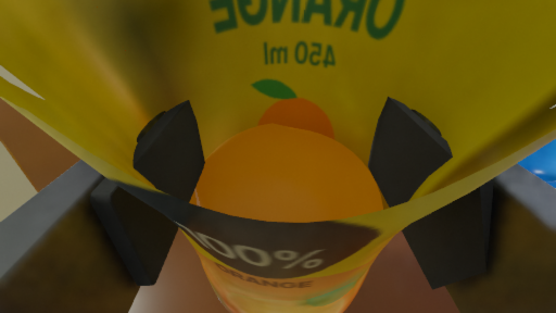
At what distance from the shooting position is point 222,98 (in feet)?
0.25

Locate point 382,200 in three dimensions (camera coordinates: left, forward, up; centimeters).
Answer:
(-3.3, 7.9, -1.4)

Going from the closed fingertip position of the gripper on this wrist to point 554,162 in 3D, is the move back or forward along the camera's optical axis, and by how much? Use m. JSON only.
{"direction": "forward", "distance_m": 0.095}

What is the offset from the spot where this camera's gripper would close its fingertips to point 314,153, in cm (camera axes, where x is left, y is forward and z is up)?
(-1.0, 1.2, -0.6)

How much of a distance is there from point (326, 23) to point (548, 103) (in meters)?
0.05

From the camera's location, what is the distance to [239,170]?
8.0 cm

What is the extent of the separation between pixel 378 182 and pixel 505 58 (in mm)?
42

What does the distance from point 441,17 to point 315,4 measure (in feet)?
0.10

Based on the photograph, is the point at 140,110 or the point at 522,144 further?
the point at 140,110

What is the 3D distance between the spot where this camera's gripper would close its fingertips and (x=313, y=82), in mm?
19

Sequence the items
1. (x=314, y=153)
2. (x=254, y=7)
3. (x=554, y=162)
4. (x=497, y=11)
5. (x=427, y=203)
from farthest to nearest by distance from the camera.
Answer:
(x=554, y=162) → (x=314, y=153) → (x=254, y=7) → (x=497, y=11) → (x=427, y=203)

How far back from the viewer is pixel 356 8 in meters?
0.06

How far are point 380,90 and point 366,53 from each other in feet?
0.03

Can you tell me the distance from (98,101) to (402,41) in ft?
0.20

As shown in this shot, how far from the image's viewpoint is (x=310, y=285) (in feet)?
0.15

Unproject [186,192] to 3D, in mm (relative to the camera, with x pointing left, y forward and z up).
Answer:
(23, 64, -9)

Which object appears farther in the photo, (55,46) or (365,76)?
(365,76)

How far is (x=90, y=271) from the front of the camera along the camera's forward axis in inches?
1.40

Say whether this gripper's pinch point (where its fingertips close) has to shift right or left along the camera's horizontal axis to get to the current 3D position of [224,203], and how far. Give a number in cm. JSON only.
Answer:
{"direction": "left", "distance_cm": 1.8}

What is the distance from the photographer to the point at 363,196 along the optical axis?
0.08m

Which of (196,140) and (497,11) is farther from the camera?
(196,140)

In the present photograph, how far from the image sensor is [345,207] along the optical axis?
76mm

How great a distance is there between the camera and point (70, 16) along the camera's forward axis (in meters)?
0.04

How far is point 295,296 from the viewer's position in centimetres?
5.4

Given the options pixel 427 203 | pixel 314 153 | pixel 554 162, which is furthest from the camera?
pixel 554 162

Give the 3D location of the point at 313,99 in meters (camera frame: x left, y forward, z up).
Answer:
(-0.012, 0.084, 0.019)
